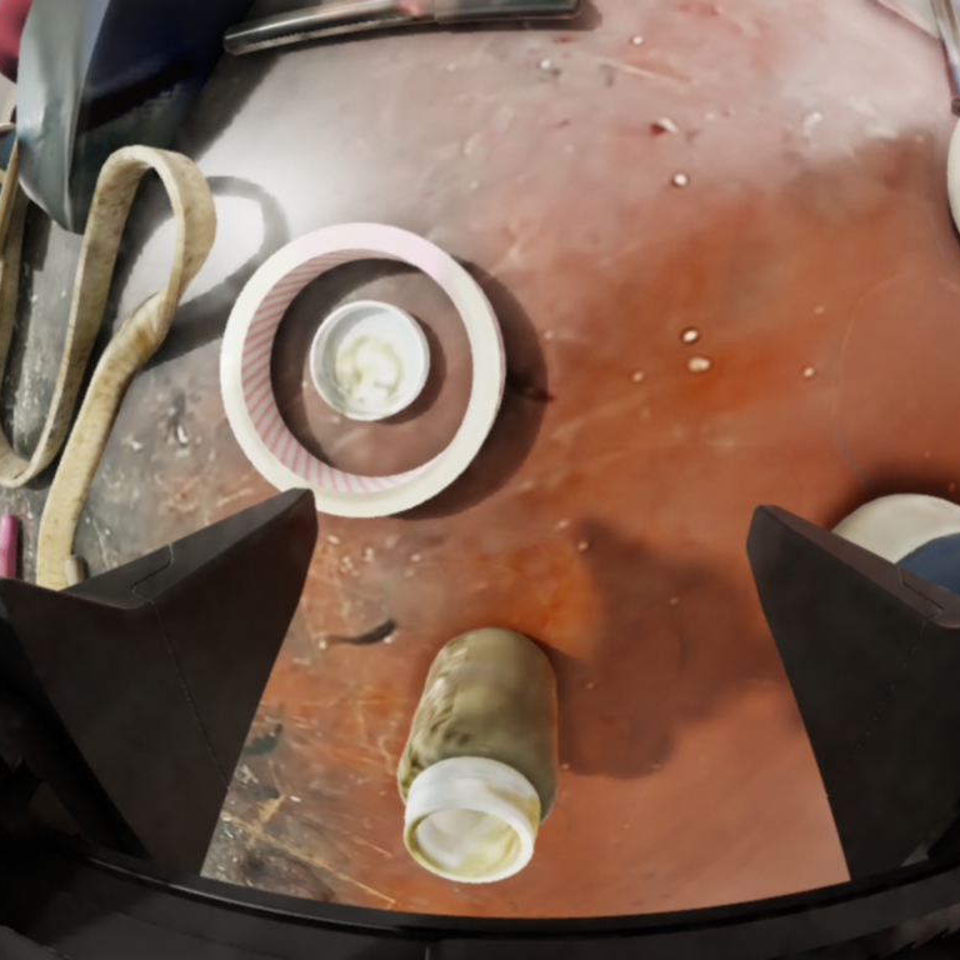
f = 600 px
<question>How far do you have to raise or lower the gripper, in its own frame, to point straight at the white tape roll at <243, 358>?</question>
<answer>up 14 mm</answer>
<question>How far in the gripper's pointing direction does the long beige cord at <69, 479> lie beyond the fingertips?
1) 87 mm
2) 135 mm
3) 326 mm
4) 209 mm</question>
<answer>1</answer>
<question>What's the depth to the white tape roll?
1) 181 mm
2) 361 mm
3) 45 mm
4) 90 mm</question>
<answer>1</answer>
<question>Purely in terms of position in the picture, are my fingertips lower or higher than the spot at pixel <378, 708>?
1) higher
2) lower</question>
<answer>1</answer>
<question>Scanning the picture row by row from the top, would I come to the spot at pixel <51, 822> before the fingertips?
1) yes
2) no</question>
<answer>2</answer>
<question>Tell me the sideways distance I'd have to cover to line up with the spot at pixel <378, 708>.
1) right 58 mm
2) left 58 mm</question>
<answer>2</answer>
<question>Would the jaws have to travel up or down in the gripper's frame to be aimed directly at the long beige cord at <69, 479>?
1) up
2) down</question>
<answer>2</answer>
